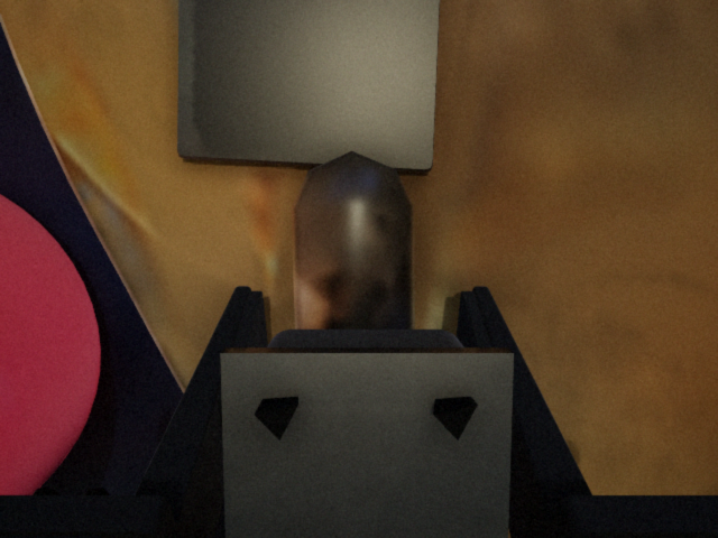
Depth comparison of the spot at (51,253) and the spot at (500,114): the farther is the spot at (51,253).
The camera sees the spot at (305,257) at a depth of 14.7 cm.
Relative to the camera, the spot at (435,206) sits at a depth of 16.3 cm.
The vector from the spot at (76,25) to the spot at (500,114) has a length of 12.1 cm.
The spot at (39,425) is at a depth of 18.4 cm.
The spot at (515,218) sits 16.4 cm from the camera.
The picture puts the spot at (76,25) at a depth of 15.4 cm.
